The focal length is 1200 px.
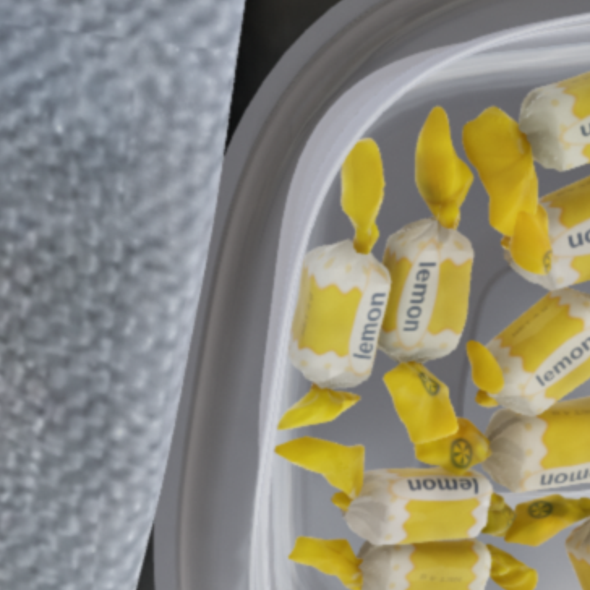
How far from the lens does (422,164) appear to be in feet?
0.683

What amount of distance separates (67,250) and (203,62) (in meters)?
0.038

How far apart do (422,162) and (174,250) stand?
46 millimetres

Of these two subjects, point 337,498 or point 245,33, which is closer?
point 245,33

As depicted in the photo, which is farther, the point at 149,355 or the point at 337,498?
the point at 337,498

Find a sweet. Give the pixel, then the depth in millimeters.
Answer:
(367, 508), 222 millimeters

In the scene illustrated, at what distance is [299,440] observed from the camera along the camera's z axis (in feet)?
0.707

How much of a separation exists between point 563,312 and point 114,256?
8.0 centimetres

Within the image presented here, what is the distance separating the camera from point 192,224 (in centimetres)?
19.7

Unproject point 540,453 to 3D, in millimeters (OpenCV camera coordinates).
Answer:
(46, 29, 223)

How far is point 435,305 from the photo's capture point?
0.207m

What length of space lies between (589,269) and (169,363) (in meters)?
0.075

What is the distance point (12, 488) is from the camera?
20.5cm

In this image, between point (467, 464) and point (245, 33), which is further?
point (467, 464)

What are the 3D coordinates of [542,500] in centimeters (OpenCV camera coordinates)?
(5.0, 4.1, 24.1)

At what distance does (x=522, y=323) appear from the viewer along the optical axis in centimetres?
22.0

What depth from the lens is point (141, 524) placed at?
21.1 cm

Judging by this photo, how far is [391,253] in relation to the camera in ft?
0.689
